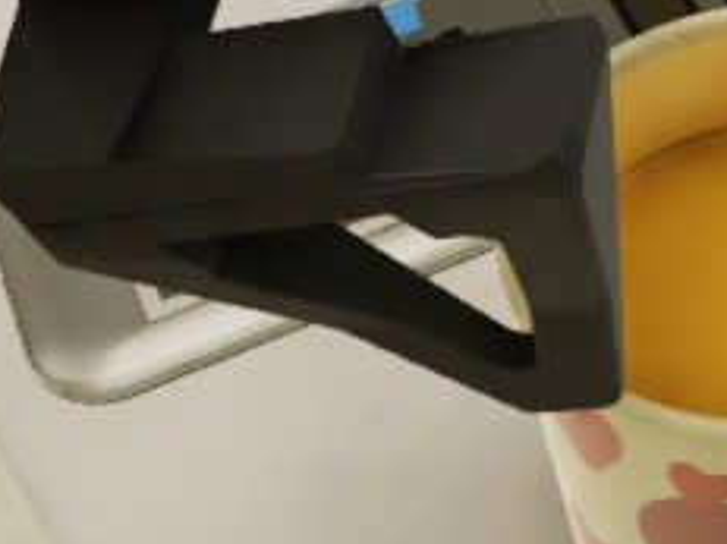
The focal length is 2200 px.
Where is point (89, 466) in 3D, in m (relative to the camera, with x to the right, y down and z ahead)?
(-0.055, 0.040, 0.447)

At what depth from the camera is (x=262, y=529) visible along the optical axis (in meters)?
0.430

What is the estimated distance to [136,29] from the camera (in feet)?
0.795

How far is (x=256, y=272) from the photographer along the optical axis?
256mm

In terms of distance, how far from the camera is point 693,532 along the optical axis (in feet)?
1.099

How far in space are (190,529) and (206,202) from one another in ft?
0.692

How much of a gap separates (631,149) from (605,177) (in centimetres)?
13.3

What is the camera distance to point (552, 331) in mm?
265

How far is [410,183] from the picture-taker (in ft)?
0.723

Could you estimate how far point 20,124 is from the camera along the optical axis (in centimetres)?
23.7

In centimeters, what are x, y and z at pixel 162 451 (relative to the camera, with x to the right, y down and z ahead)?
(-4.1, 3.6, 44.6)

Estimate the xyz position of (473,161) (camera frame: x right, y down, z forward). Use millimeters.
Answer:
(11, -11, 218)

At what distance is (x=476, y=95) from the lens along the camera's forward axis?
8.81 inches

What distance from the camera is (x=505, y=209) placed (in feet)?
0.727
